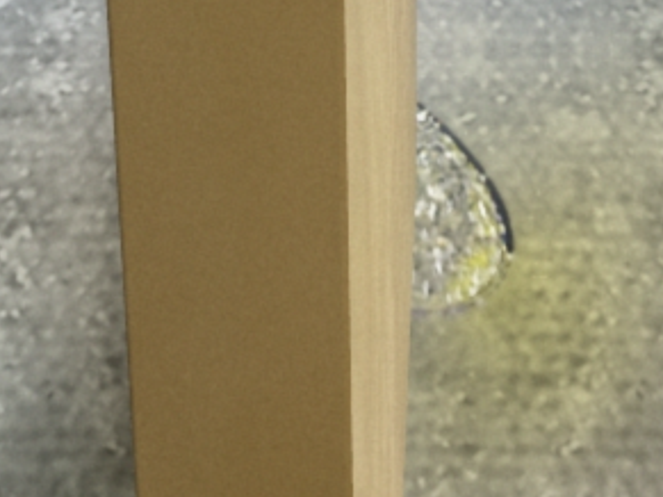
So is the spot at (181,217) further from the camera than 0.04 m, would you say? (yes/no) -> Yes
At what distance from the camera does the spot at (529,172) appear (m)? -> 0.546 m
Taking 0.8 m as the threshold, is the spot at (78,345) beyond it from the camera? (yes/no) -> No
Please determine how far apart the spot at (78,345) and the spot at (570,251) are. (in m) -> 0.207 m
